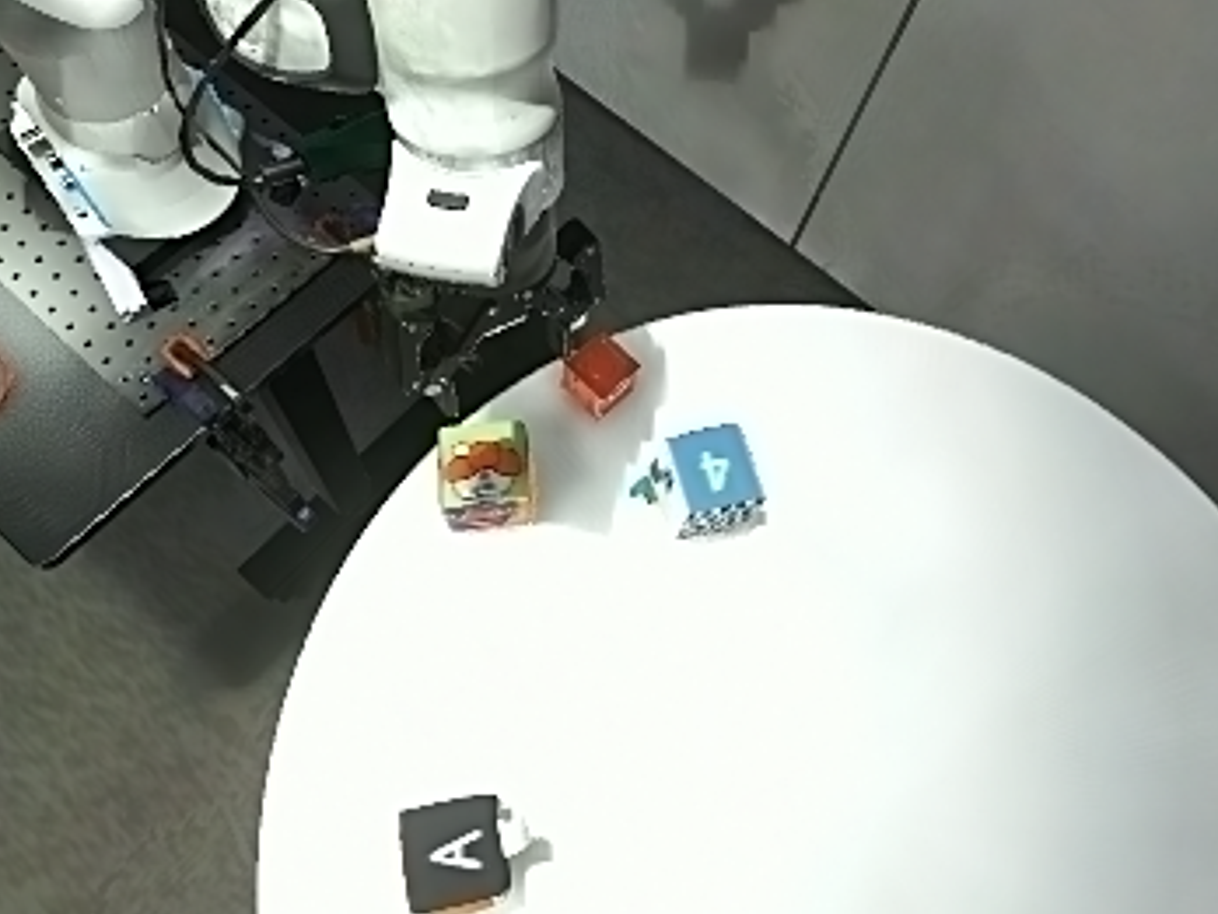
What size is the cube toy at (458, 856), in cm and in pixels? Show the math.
True size ≈ 9.3 cm
Edges: (399, 866), (524, 845)
Apparent size = √((524 - 399)² + (866 - 845)²) = 127 px
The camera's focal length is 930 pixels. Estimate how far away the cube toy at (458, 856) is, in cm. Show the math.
Distance = focal length × true size / apparent size = 930 × 9.3 / 127 = 68.1 cm
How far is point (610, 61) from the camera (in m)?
1.839
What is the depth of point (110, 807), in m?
1.422
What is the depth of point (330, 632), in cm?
82.2
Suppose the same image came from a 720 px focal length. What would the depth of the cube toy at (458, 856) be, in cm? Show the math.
Distance = focal length × true size / apparent size = 720 × 9.3 / 127 = 52.7 cm
